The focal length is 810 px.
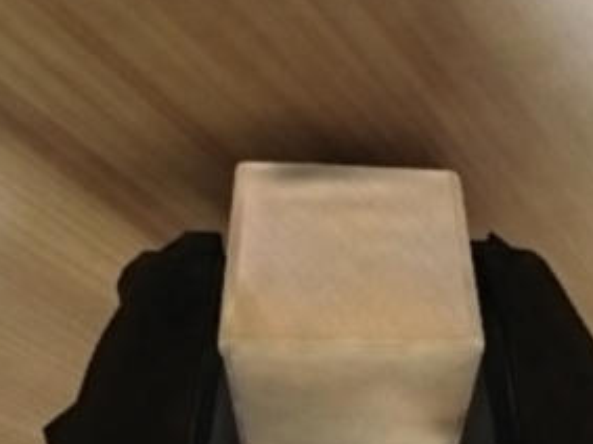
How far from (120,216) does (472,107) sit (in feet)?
0.196

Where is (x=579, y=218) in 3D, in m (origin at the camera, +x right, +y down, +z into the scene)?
(0.047, -0.001, 0.133)

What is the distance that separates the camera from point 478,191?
129 mm

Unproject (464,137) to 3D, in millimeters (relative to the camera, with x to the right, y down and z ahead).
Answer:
(25, -13, 121)

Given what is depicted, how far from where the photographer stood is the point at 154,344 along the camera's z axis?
0.311 ft

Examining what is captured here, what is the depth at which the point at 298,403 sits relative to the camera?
0.332ft

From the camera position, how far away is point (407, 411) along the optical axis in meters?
0.102

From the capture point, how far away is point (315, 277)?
0.320ft

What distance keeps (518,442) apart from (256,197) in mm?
44

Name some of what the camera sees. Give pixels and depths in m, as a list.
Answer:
- wooden cube (369,315): 0.094 m

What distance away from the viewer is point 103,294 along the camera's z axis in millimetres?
151

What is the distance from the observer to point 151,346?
0.095 meters

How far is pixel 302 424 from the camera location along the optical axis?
0.105m
